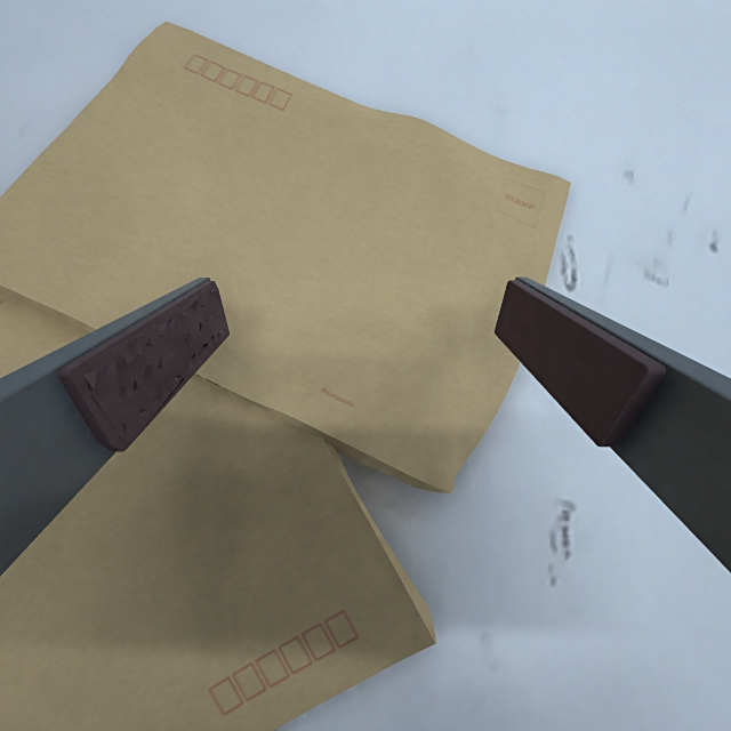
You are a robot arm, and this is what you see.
<question>I want to know how far point (355, 211) is from the camera.
A: 21.6 cm
B: 13.6 cm
C: 8.6 cm</question>
<answer>B</answer>
<question>How far away from the viewer does point (161, 478) sit?
A: 6.2 cm
B: 11.4 cm
C: 21.2 cm
D: 3.3 cm</question>
<answer>B</answer>
<question>Depth reading at point (197, 649)?
A: 10.8 cm
B: 19.8 cm</question>
<answer>A</answer>
